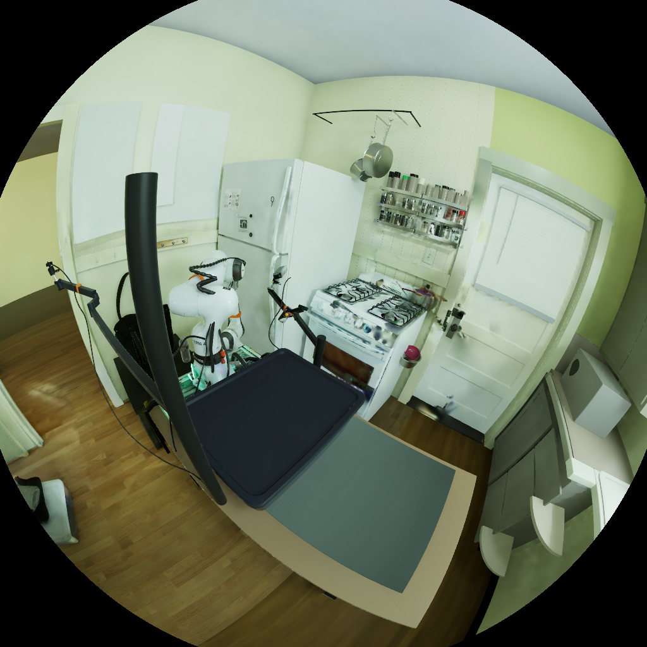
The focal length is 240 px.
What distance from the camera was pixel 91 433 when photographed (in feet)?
3.401

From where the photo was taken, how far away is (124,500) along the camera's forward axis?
2.588ft

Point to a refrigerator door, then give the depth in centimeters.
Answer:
[271,217], 119.7 centimeters

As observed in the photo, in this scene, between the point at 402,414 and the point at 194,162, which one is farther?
the point at 402,414

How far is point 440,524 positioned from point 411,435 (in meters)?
1.277

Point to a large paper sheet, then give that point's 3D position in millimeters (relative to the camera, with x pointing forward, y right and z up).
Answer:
(95,188), at (721, -1248, 737)

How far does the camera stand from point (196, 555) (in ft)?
2.287

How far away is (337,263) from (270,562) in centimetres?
196.4

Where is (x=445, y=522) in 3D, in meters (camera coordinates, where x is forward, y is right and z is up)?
(0.502, 0.387, -0.634)

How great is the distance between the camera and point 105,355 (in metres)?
1.173

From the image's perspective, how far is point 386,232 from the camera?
1.658 metres

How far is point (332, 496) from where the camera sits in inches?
23.26

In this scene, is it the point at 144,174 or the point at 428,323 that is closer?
the point at 144,174

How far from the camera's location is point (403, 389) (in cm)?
197.1

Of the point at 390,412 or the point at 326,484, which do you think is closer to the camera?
the point at 326,484

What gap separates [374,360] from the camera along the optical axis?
4.483 feet

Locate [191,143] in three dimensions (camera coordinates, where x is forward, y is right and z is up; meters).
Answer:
(1.078, -0.858, 1.170)

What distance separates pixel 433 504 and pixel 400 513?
0.411 ft

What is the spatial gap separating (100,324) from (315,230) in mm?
1217
